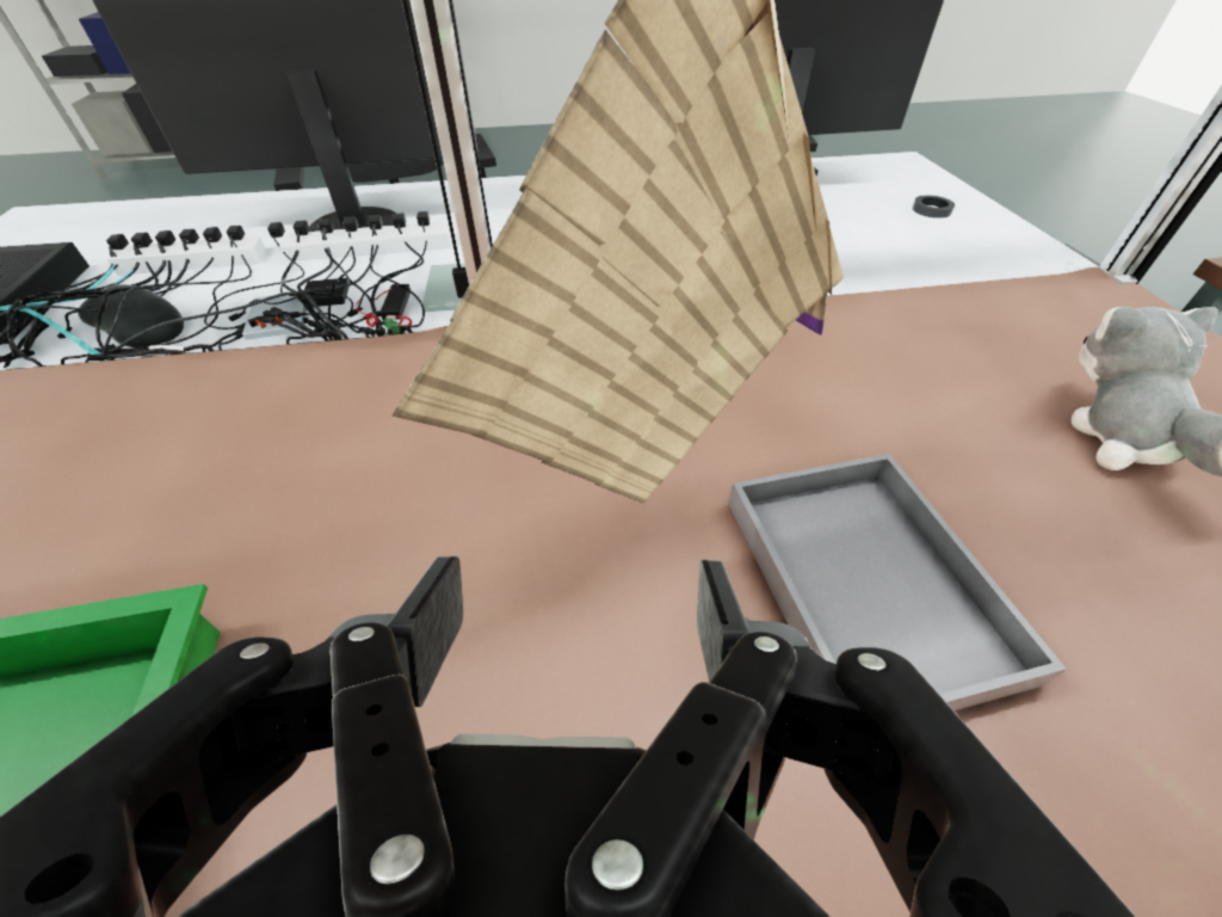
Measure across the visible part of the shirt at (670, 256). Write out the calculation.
Physical span ≈ 30.6 cm
Edge pixels: (556, 467), (783, 49)
Apparent span = √((783 - 556)² + (467 - 49)²) = 476 px
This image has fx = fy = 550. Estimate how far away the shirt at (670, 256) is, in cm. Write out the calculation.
Depth = focal length × physical span / apparent span = 550 × 30.6 / 476 = 35.4 cm
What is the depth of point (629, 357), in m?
0.41
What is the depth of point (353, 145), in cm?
115.1
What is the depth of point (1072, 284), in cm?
105.7
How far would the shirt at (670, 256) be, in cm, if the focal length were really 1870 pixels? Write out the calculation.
Depth = focal length × physical span / apparent span = 1870 × 30.6 / 476 = 120.2 cm
